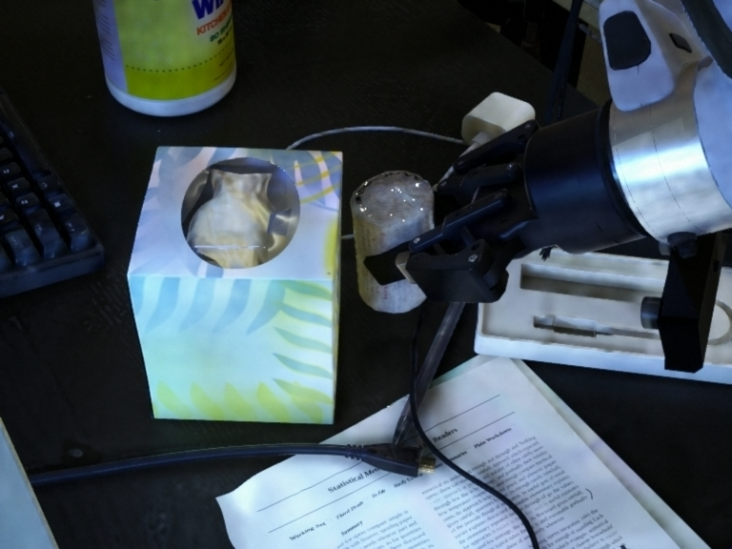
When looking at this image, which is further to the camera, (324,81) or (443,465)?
(324,81)

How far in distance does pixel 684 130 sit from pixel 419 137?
377mm

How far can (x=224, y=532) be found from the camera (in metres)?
0.66

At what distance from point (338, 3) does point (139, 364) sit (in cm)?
44.5

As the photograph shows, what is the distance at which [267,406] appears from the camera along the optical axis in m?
0.70

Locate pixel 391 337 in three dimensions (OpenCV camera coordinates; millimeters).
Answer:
(17, 42, 764)

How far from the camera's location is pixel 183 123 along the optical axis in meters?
0.92

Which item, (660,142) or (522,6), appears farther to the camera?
(522,6)

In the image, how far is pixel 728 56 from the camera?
1.714ft

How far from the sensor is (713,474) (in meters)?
0.69

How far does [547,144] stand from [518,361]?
18.6 cm

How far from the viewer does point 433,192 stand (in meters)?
0.71

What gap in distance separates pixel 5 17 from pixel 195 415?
489 mm

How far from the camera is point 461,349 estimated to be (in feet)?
2.49

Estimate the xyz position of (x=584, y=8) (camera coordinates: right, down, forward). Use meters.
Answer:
(0.193, -0.235, 1.012)

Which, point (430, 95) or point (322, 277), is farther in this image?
point (430, 95)

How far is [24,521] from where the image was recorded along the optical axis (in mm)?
308
